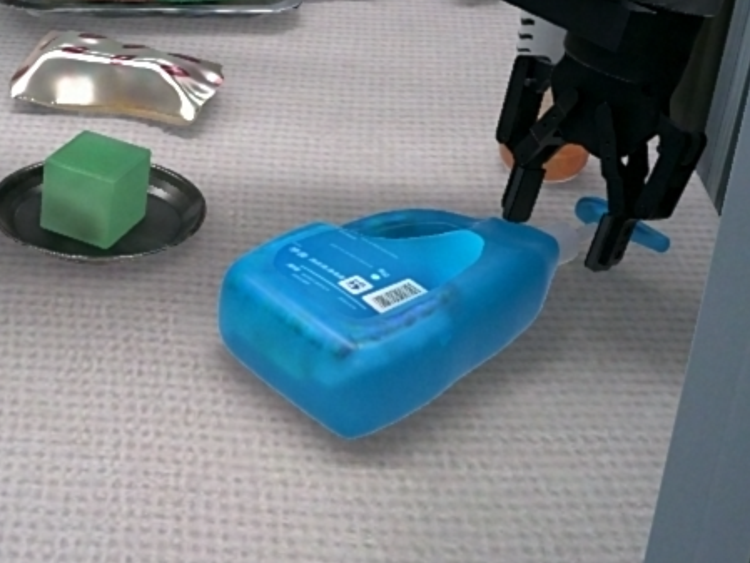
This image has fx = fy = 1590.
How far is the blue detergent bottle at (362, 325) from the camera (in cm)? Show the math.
Real span ≈ 19.7 cm
Edge pixels: (225, 346), (546, 298)
Span in the image = √((546 - 225)² + (346 - 298)²) = 325 px
Depth = focal length · real span / span in the image = 1590 · 19.7 / 325 = 96.4 cm
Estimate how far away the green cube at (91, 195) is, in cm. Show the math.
Real span ≈ 7.3 cm
Edge pixels: (78, 240), (110, 137)
Span in the image = √((110 - 78)² + (240 - 137)²) = 108 px
Depth = focal length · real span / span in the image = 1590 · 7.3 / 108 = 107.5 cm
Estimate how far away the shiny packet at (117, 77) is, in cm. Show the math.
Real span ≈ 14.6 cm
Edge pixels: (23, 63), (213, 92)
Span in the image = √((213 - 23)² + (92 - 63)²) = 192 px
Depth = focal length · real span / span in the image = 1590 · 14.6 / 192 = 120.9 cm
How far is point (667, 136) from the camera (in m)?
0.947
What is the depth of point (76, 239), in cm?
103.7
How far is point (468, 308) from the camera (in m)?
0.893
